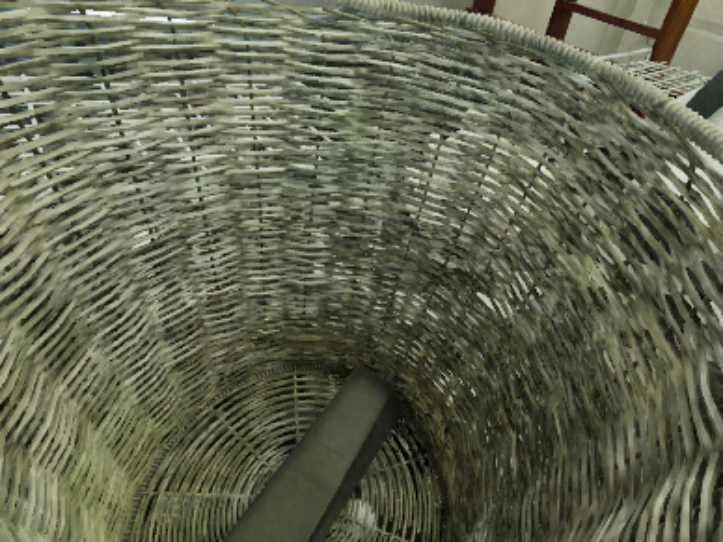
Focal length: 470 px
Which is closer: the dark rectangular block located at (282,518), the spot at (632,189)? -> spot at (632,189)
Find the distance between the spot at (634,284) and the camera. Use inches. Leave out the unit. -> 6.8
depth of the spot at (414,112)
Use inches. Leave out the unit. -> 9.8
I'm trying to tell which is farther from the camera, the spot at (537,112) or the spot at (712,43). -> spot at (712,43)
Range to the spot at (686,121)? Use inches. Leave out the unit. -> 6.2
Report the depth value at the spot at (205,220). Use inches. Leave out the unit. -> 10.5
